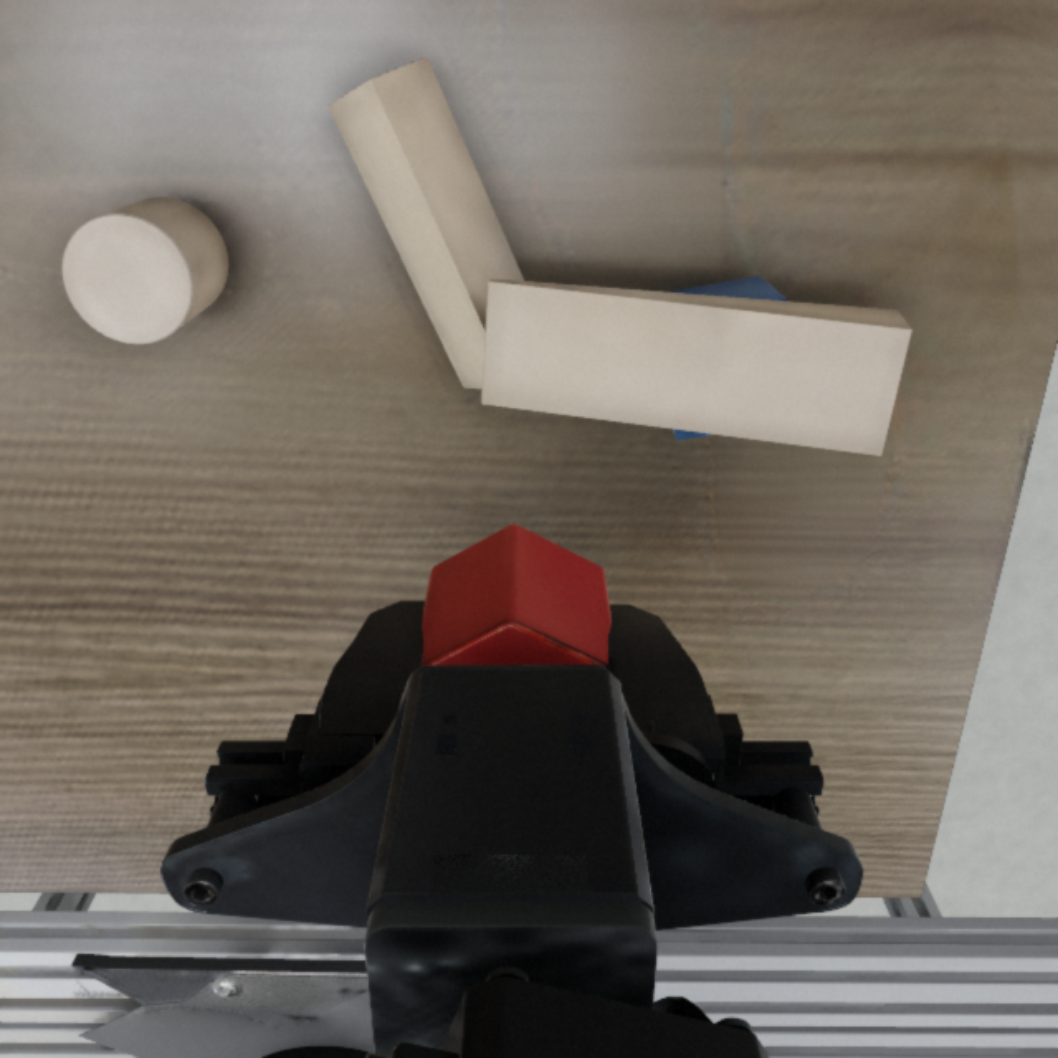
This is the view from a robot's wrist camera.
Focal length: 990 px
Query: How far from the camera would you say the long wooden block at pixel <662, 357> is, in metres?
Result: approx. 0.221 m
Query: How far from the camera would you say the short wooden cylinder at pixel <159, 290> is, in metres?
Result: approx. 0.222 m
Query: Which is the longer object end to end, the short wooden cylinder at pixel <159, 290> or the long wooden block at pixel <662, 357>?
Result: the long wooden block
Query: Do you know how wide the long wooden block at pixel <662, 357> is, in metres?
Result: approx. 0.030 m
